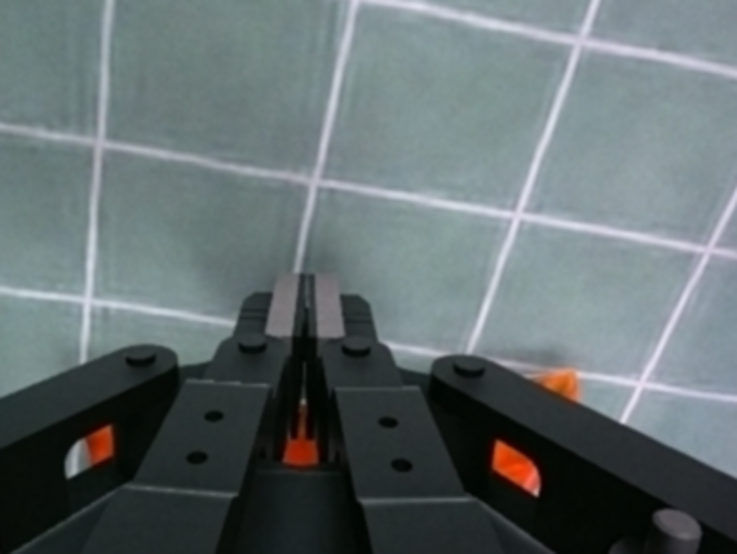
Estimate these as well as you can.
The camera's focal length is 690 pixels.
sideways offset point (468, 42) vs gripper -> Right 32 mm.
In the gripper's frame of reference, is point (468, 42) up or down from the jaws' axis, and how much? -> Up 60 mm.
Determine the axial distance between the fingertips and point (468, 42). -> ~7 mm.
